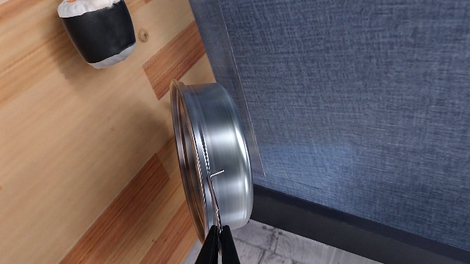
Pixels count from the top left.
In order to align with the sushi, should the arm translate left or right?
Left!
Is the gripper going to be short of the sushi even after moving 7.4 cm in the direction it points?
No.
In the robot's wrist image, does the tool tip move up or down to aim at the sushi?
Camera frame says up.
